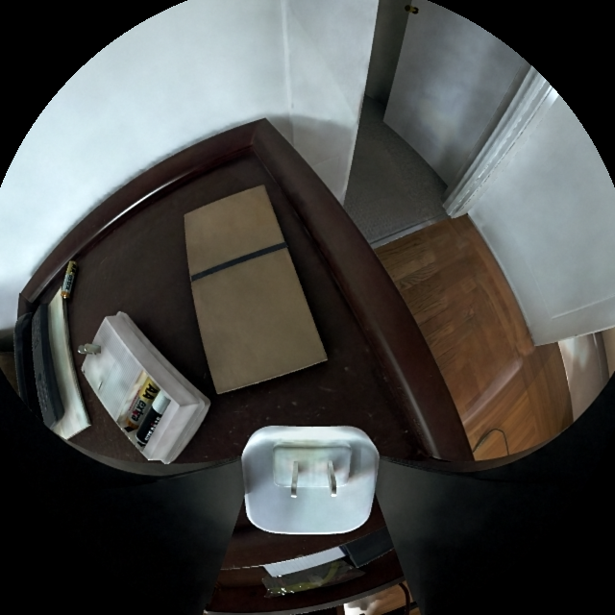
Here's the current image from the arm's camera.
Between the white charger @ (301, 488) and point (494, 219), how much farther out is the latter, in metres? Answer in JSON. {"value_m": 0.746}
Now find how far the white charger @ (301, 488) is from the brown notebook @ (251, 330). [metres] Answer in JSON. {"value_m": 0.105}
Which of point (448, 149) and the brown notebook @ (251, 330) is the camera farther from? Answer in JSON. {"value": "point (448, 149)"}
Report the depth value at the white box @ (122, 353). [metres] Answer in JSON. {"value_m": 0.128}
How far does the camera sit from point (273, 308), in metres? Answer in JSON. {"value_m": 0.155}
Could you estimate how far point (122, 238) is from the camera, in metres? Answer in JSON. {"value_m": 0.202}
